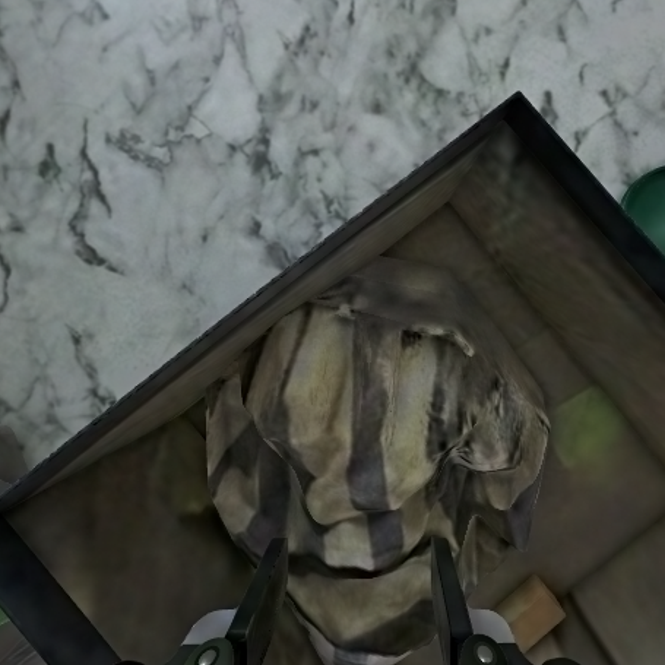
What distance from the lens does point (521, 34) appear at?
0.589ft

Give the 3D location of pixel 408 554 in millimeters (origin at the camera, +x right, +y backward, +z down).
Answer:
(49, -176, 122)

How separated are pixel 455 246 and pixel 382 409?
0.137 metres

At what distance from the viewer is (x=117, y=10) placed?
236 millimetres

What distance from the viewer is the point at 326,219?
22.6 centimetres

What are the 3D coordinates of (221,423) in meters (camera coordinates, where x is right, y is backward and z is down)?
(-0.067, -0.231, 0.058)

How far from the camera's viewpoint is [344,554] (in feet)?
0.577

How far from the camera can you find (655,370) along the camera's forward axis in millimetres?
135

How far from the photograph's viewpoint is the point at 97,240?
26.1 centimetres

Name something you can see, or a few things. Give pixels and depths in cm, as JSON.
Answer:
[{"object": "striped cloth", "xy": [345, 434], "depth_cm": 15.8}]

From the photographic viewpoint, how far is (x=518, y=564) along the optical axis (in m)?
0.229

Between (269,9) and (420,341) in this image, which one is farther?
(269,9)

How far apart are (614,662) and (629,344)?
0.205 meters

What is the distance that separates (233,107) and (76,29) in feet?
0.434

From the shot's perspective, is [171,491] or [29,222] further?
[29,222]

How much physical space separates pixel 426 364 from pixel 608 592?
22.1 centimetres

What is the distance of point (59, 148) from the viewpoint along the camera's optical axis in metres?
0.257

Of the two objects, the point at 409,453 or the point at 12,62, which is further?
the point at 12,62
